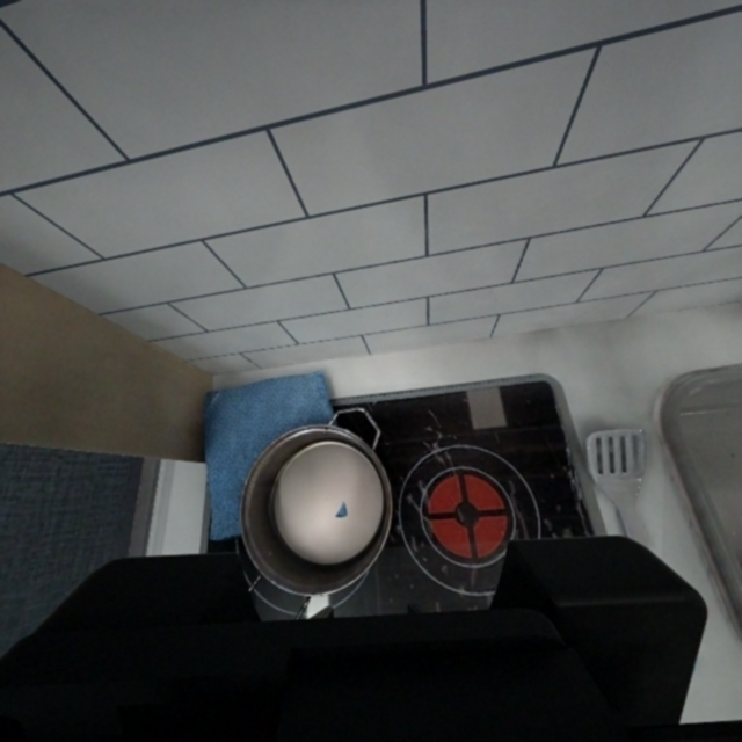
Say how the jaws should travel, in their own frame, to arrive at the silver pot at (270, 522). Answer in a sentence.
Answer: It's 0.068 m to the left, 0.027 m down and 0.094 m forward in the gripper's frame.
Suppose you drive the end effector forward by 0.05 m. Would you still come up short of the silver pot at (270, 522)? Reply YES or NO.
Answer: YES.
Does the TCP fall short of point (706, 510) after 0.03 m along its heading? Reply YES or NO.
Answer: YES.
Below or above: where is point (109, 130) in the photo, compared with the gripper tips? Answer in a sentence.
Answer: In the photo, point (109, 130) is above the gripper tips.
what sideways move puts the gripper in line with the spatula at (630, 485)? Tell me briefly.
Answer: Should be 0.169 m to the right.
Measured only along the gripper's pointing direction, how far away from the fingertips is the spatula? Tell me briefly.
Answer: Close to 0.070 m.
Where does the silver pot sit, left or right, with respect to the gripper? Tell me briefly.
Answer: Looks like left.
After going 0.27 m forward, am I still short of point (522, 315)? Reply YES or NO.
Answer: NO.
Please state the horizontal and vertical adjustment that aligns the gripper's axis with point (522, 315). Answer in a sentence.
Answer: The sideways and vertical offset from the gripper's axis to point (522, 315) is 0.114 m to the right and 0.116 m up.
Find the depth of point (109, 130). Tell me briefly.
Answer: Maybe 0.099 m.
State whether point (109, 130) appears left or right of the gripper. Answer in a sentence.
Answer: The answer is left.
